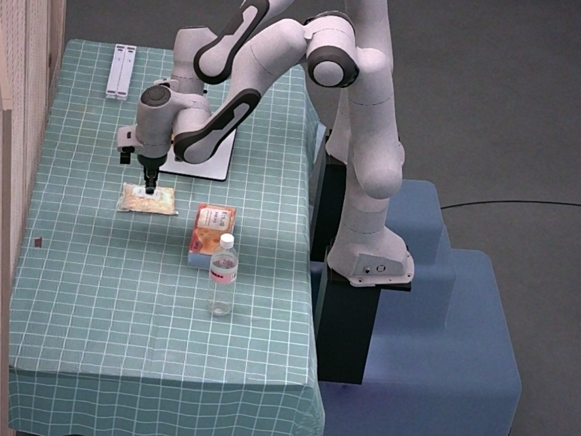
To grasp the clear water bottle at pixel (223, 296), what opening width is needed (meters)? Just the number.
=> 0.06
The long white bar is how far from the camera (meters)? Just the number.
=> 4.34
